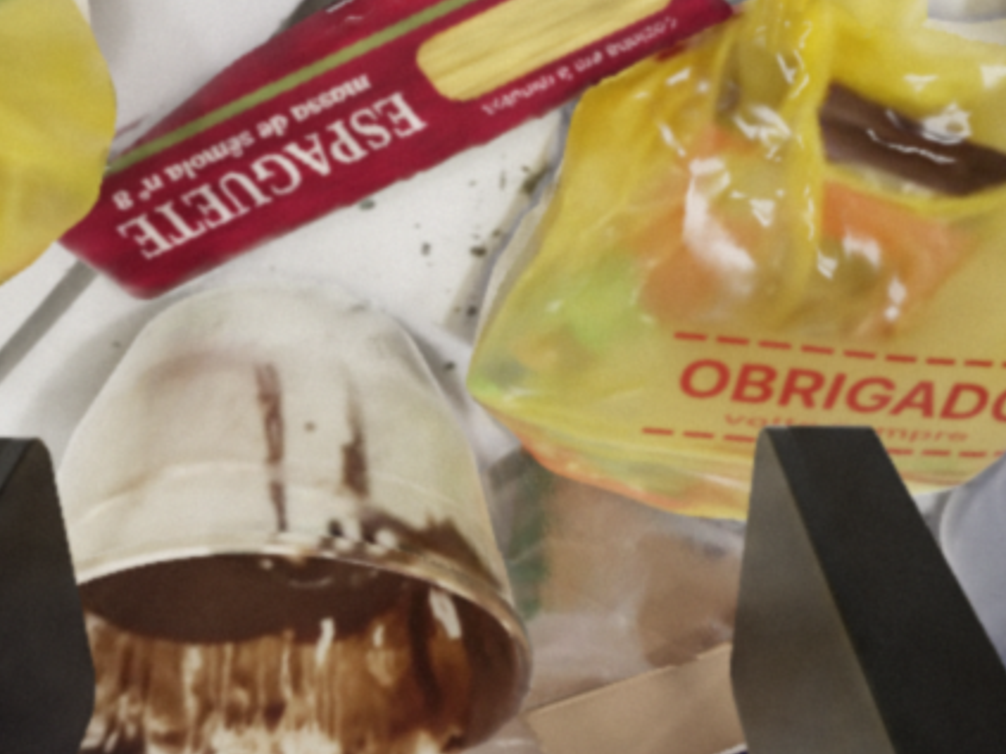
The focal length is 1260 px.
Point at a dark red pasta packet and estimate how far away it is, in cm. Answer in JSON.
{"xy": [453, 20], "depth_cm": 43.0}
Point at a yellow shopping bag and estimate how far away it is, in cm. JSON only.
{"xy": [745, 196], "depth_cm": 44.7}
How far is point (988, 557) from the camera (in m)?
0.641
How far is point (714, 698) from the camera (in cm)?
66.3
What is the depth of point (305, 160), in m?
0.469
